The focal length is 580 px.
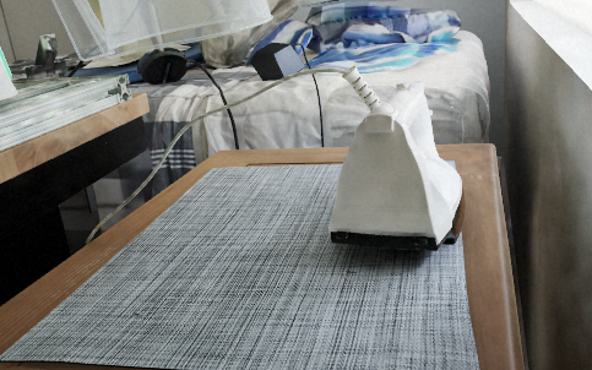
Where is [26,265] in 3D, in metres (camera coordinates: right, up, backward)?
(-0.310, -0.092, -0.671)

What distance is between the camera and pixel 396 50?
1.51 m

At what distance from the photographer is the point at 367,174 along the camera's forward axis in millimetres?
477

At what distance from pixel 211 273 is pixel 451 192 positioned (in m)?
0.23

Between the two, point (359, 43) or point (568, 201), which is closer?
point (568, 201)

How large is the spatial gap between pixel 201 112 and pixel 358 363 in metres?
0.92

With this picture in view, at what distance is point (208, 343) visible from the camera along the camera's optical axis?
41.1 centimetres

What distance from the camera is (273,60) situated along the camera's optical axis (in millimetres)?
1342

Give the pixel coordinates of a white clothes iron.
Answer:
[422, 207]

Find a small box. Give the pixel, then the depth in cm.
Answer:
(270, 65), 134.9 cm

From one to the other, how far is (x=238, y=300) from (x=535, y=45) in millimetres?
880

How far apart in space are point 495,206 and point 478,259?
4.84 inches

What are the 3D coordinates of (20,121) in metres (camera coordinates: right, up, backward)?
(-0.307, 0.070, -0.652)

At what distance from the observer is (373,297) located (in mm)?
446

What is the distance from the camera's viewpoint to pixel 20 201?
25.83 inches

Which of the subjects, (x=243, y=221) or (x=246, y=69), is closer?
(x=243, y=221)

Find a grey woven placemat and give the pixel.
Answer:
(322, 305)

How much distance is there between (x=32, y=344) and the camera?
429 mm

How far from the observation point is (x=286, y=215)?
0.63m

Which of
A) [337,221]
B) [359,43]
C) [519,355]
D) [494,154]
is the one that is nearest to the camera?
[519,355]
